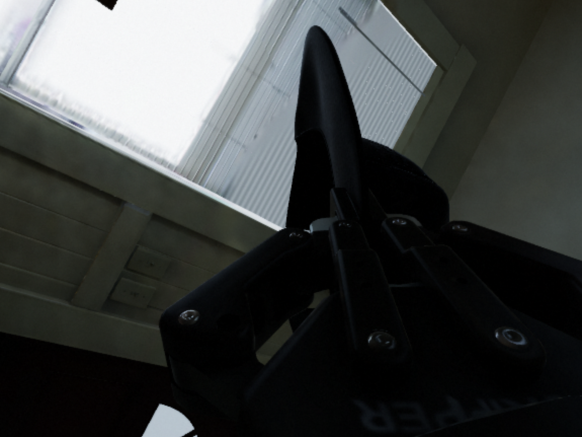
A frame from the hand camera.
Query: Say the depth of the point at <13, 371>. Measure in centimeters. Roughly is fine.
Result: Approximately 96 cm.
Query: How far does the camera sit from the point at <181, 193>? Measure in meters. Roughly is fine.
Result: About 1.02 m from the camera.
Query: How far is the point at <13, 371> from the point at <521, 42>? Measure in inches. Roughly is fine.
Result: roughly 91 in
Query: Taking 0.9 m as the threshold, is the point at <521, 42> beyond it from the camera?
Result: Yes
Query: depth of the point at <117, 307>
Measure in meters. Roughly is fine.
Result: It's roughly 1.04 m from the lens.
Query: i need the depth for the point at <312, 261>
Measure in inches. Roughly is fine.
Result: The camera is 5 in from the point at <312, 261>.
